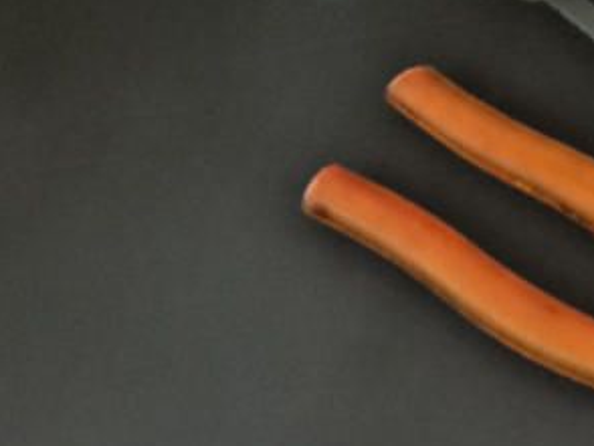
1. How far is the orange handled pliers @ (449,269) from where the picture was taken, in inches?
31.7 inches
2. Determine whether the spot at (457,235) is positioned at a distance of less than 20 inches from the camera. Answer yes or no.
No
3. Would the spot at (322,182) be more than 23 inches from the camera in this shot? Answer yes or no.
Yes
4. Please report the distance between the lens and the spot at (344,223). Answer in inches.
32.2 inches
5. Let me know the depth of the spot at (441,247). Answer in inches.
31.7 inches
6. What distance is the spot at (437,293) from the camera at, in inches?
32.0 inches
